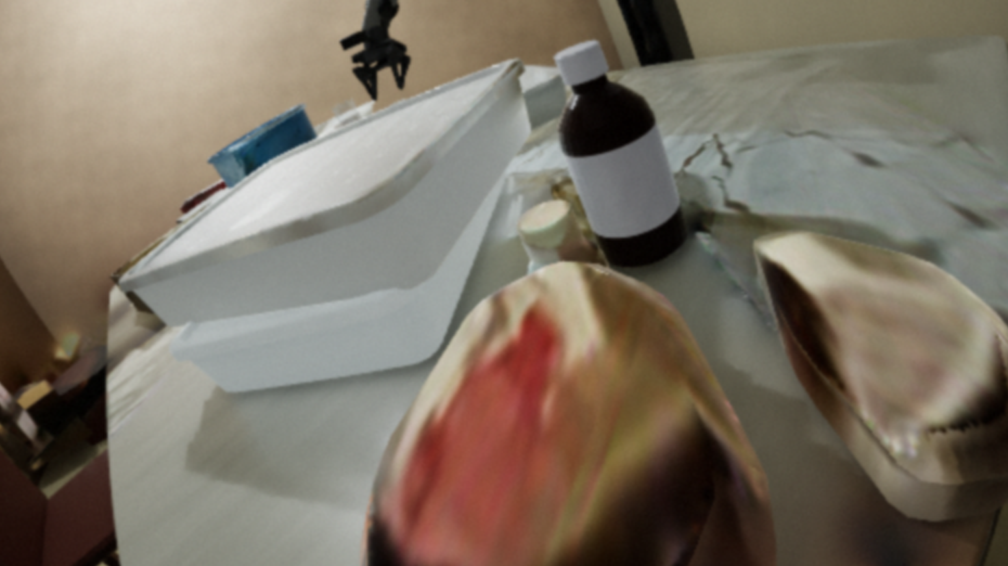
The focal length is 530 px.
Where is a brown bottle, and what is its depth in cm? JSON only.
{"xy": [613, 179], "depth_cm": 31.3}
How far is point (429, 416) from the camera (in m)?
0.18
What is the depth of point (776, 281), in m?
0.23
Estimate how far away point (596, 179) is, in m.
0.32
